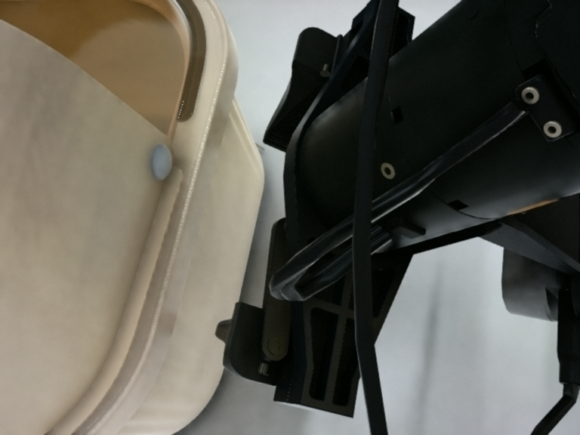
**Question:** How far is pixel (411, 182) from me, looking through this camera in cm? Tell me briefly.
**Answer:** Pixel (411, 182) sits about 11.7 cm away.

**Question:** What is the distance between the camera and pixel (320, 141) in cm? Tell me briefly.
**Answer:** Approximately 17.5 cm.

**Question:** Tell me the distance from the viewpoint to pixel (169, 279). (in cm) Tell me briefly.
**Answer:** Approximately 21.6 cm.

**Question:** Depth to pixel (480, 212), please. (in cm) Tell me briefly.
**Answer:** I'd estimate 14.3 cm.

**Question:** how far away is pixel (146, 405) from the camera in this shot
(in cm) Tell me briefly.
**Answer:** Roughly 25.0 cm from the viewpoint.

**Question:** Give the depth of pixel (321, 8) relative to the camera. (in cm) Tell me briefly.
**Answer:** It's roughly 43.3 cm from the lens.

